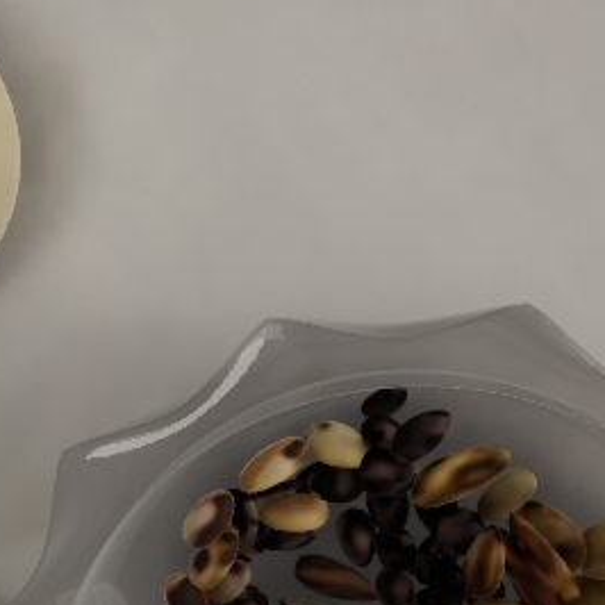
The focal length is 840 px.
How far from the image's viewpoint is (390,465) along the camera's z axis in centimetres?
19.8

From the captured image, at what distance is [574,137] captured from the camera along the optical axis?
20.0 centimetres

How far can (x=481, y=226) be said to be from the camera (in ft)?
0.672

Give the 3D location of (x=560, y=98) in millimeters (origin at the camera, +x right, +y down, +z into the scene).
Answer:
(61, -48, 199)

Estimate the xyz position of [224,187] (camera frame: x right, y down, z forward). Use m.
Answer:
(-0.019, -0.028, 0.205)

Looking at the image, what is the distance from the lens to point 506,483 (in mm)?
202

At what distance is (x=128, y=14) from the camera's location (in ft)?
0.651

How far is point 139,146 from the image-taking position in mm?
204

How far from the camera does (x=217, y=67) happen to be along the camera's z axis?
20.0cm

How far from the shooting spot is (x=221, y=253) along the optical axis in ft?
0.683

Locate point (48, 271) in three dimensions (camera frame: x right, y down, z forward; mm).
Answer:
(-64, -8, 211)

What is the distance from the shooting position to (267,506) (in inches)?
7.86
